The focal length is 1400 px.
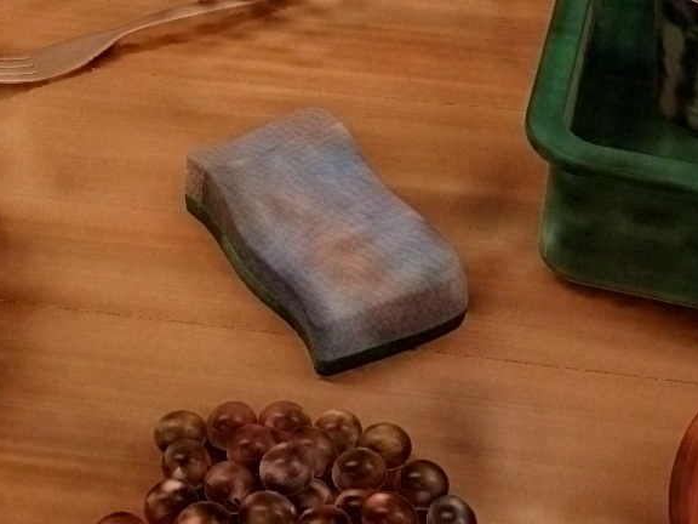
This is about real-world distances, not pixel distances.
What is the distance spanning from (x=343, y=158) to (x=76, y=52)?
0.17 metres

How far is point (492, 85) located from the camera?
0.66 meters

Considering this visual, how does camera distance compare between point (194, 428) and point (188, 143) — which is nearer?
point (194, 428)

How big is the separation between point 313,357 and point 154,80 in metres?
0.19

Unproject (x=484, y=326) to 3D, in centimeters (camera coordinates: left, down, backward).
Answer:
(-5.4, 2.6, -55.9)

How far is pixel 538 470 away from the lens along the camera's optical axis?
1.679 feet

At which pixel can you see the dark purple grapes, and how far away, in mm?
[286,495], 479 mm

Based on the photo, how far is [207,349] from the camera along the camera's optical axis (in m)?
0.55

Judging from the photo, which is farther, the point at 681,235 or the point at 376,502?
the point at 681,235

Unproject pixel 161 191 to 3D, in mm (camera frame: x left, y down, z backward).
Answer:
(82, -31, -610)

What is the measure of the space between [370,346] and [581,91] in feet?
0.61

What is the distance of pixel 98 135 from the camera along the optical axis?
0.64 metres

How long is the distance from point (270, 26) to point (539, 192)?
16.9 cm

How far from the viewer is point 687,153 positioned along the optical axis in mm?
625

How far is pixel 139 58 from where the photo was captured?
673 mm

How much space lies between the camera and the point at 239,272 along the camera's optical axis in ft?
1.87

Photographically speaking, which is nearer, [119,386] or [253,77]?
[119,386]

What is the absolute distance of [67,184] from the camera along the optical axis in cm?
61.2

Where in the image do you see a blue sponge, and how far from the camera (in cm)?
(308, 241), 54.7 cm

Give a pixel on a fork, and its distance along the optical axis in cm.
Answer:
(22, 63), 66.4 cm
